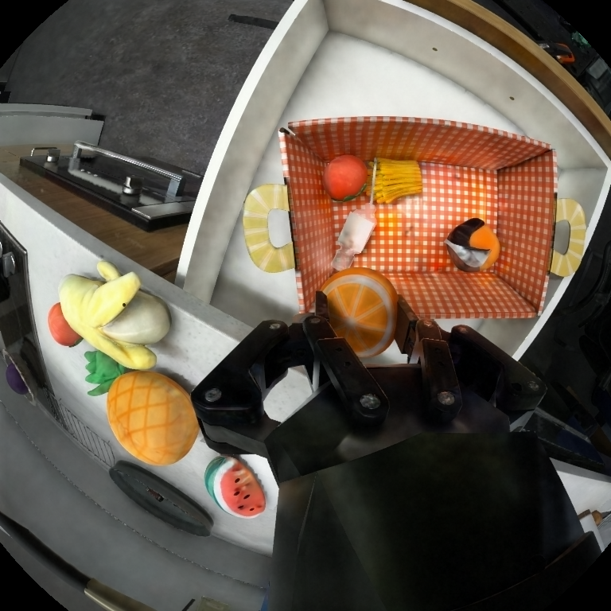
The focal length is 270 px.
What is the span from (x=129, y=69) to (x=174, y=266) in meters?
1.55

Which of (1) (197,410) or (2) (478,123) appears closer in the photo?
(1) (197,410)

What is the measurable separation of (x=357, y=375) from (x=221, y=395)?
1.73 inches

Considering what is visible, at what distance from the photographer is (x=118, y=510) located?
399 millimetres

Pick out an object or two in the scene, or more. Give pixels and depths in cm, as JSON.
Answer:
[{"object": "toy watermelon slice", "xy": [223, 472], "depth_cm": 24.6}, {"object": "dark gray pan", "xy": [134, 488], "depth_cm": 44.3}, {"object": "yellow banana toy", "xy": [101, 323], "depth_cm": 16.1}, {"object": "orange pineapple toy", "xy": [169, 431], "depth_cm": 18.5}]

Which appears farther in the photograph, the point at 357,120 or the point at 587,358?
the point at 587,358

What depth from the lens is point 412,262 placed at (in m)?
0.30

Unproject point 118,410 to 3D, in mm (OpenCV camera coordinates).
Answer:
(-166, 93, 182)

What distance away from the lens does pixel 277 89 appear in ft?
0.72

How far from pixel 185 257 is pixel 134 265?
56 millimetres

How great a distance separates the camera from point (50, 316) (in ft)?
0.64

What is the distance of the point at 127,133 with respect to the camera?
96.3cm

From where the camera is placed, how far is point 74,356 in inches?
11.19

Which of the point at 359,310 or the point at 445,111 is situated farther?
the point at 445,111

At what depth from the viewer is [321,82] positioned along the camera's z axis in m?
0.24

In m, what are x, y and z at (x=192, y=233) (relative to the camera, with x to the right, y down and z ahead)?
(-0.116, -0.074, 0.249)

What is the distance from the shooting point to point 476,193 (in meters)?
0.25

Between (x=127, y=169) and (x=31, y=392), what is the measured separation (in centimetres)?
60.9
